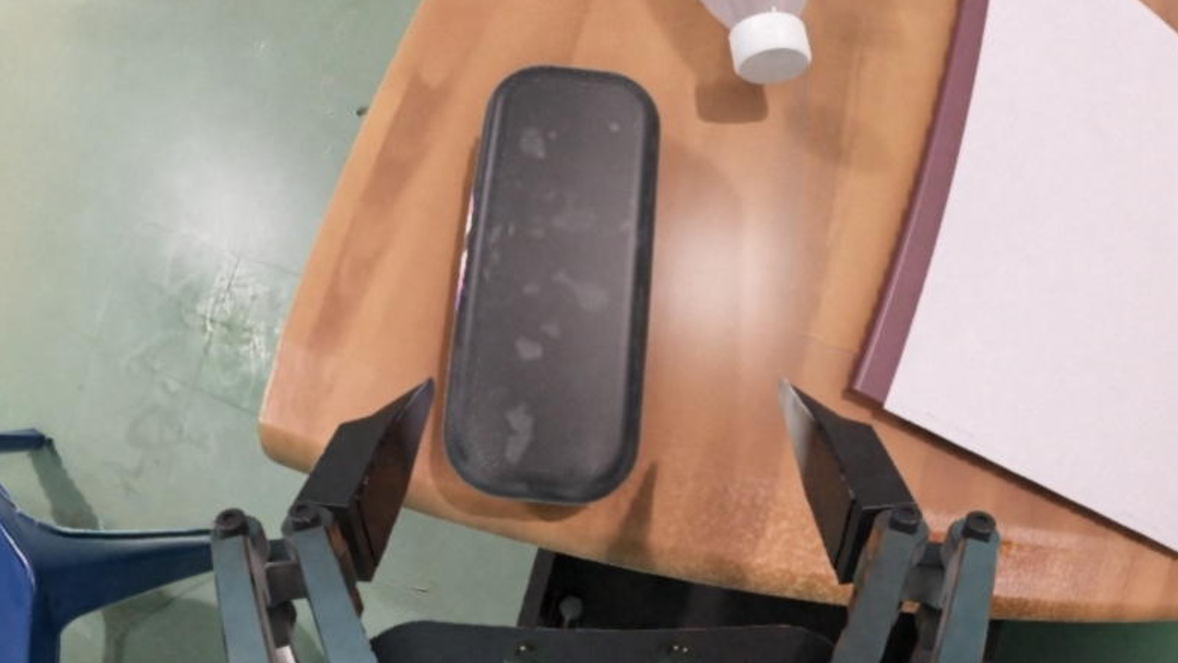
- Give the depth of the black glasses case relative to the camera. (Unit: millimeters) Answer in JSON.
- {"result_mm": 200}
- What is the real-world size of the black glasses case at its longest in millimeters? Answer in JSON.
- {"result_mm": 145}
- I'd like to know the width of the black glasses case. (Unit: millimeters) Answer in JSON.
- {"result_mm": 61}
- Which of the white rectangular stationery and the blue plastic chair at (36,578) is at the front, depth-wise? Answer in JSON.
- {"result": "white rectangular stationery"}
